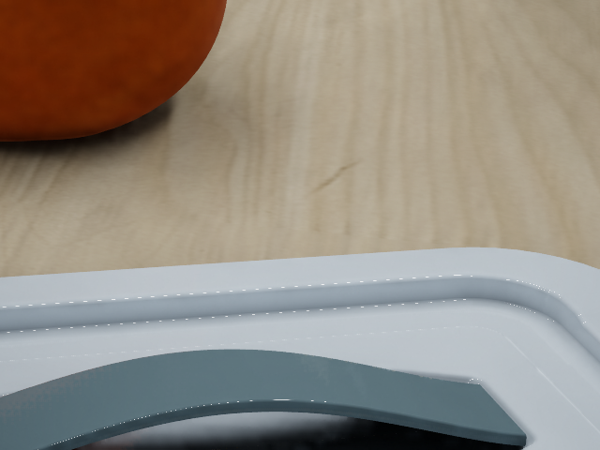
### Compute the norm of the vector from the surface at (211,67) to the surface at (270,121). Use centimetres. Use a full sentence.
The surface at (211,67) and the surface at (270,121) sit about 4.4 cm from each other.

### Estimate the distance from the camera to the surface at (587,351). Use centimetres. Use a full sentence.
The depth of the surface at (587,351) is 62.0 cm.

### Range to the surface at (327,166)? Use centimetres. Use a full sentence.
Looking through the camera, the surface at (327,166) is about 72.4 cm away.

